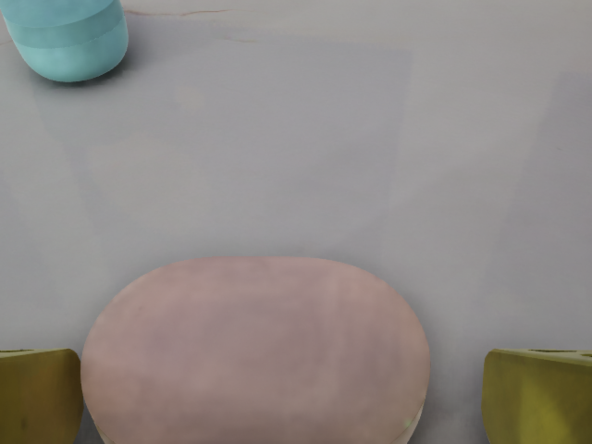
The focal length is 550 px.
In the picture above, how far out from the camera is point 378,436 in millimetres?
84

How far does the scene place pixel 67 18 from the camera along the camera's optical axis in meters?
0.184

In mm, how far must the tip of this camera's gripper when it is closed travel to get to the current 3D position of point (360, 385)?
19

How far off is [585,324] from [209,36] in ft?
0.585

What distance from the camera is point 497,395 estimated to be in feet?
0.301

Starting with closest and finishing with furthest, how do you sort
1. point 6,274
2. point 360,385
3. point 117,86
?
point 360,385
point 6,274
point 117,86

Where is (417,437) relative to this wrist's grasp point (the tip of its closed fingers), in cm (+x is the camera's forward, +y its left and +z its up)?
(0.8, -2.7, -1.3)

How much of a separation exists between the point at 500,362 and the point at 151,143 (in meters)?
0.128

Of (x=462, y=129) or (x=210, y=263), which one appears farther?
(x=462, y=129)

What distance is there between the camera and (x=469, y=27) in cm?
24.0

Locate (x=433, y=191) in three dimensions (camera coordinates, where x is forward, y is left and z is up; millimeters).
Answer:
(163, -41, 9)

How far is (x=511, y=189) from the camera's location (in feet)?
0.537

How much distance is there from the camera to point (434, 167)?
17.0cm

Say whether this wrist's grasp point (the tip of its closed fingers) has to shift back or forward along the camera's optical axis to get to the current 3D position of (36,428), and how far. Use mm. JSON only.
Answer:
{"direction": "back", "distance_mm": 19}

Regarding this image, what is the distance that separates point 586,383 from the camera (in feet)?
0.213

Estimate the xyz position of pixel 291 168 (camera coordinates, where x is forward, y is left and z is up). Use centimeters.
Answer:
(16.9, 0.1, 1.6)

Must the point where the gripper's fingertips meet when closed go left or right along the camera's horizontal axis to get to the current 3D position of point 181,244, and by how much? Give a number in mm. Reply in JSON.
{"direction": "left", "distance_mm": 28}

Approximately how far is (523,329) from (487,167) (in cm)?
6.0

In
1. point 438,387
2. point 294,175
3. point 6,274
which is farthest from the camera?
point 294,175

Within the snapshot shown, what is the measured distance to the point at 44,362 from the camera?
3.35 inches

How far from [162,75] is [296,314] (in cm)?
14.3

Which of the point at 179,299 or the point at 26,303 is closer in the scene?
the point at 179,299

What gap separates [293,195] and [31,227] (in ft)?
0.239

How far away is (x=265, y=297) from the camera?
0.098m

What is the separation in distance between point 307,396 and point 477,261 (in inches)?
2.95

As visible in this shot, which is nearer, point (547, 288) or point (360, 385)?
point (360, 385)

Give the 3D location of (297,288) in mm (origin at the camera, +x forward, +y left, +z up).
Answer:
(99, 0, -12)
